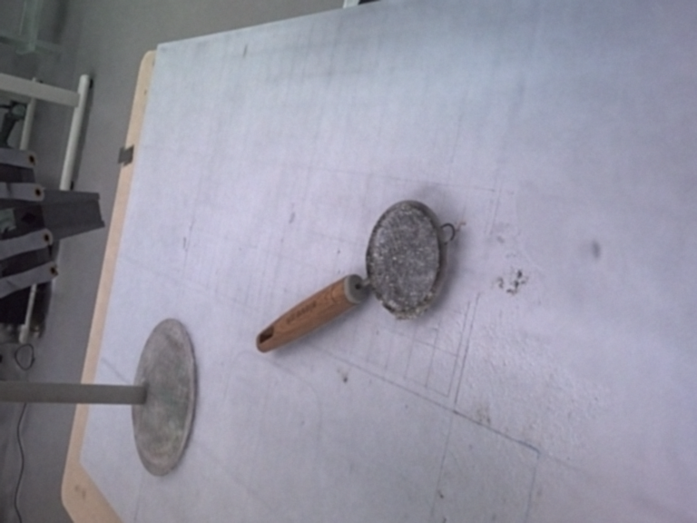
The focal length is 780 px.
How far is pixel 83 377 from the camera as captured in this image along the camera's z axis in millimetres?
1008

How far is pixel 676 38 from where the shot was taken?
1.127 feet

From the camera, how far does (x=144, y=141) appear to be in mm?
884

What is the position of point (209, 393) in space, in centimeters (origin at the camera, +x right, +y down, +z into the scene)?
(-12.0, 11.4, 66.9)

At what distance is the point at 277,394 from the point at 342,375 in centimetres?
8.4

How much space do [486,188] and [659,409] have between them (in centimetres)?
15.4

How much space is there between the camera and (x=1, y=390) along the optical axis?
651 millimetres

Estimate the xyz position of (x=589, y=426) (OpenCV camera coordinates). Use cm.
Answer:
(11.0, 7.5, 35.4)

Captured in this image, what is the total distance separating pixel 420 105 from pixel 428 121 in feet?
0.048

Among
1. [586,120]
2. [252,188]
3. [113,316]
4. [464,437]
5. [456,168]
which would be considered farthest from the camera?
[113,316]

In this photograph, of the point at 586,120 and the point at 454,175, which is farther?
the point at 454,175

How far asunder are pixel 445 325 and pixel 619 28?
179 millimetres

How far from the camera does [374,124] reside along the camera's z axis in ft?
1.713

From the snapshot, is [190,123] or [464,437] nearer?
[464,437]

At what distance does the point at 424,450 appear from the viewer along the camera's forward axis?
1.445 ft

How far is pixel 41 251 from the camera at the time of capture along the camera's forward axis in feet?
1.482

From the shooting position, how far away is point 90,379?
98.6 centimetres

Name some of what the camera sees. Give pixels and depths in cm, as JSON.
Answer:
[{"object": "mesh strainer", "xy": [306, 314], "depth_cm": 52.7}, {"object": "utensil stand", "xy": [167, 419], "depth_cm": 69.9}]
